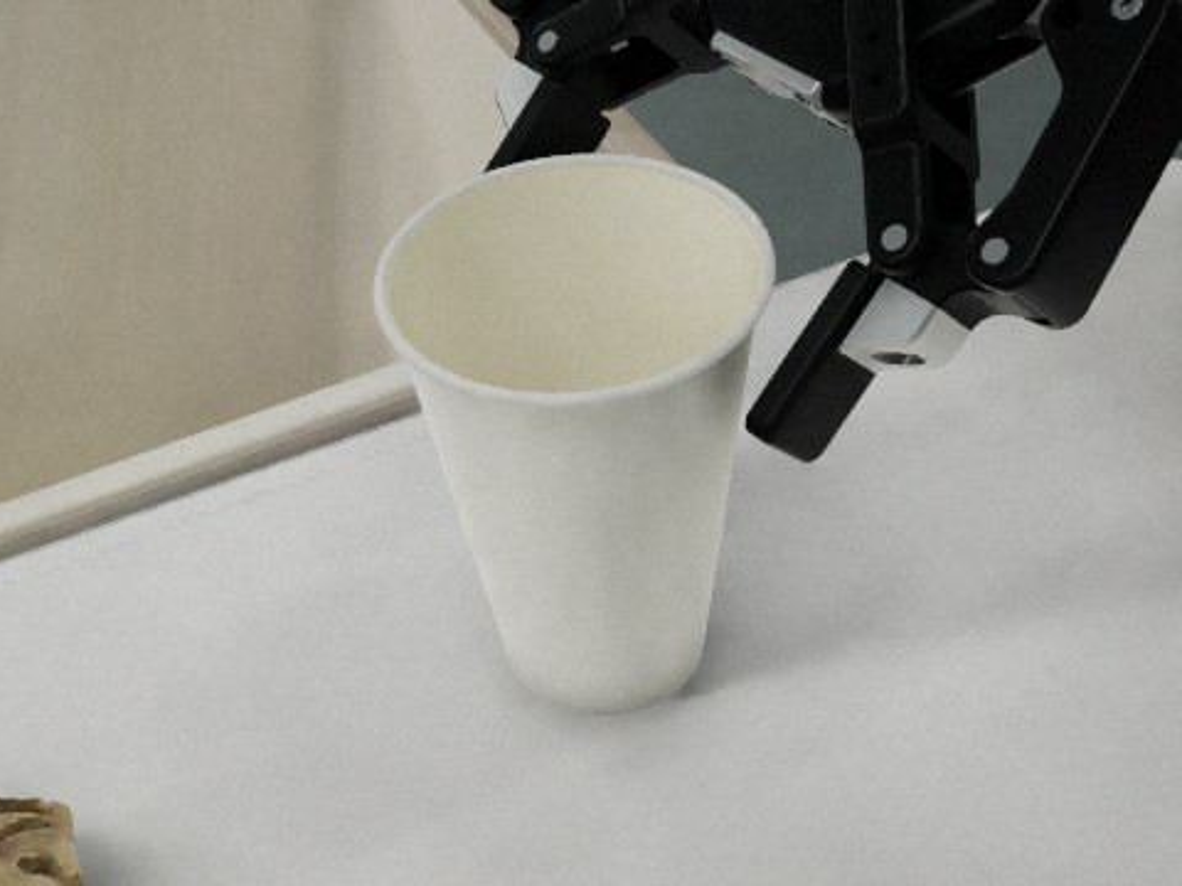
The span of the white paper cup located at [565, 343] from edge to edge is 7 cm.
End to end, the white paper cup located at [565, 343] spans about 11 cm.
